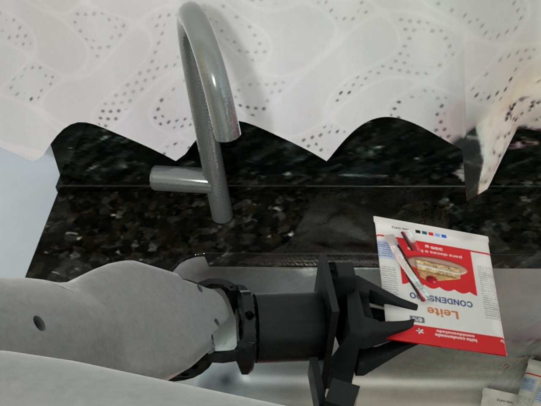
Point (247, 336) is at a depth of 0.92 meters.
Of point (102, 354) and point (262, 179), the one sitting further away is point (262, 179).
The image puts point (373, 373) at a depth of 1.28 meters.
As the crow flies, point (445, 196) to point (247, 336) is 0.39 meters.
The segment joining point (262, 179) and point (102, 354) has a length of 0.56 meters.
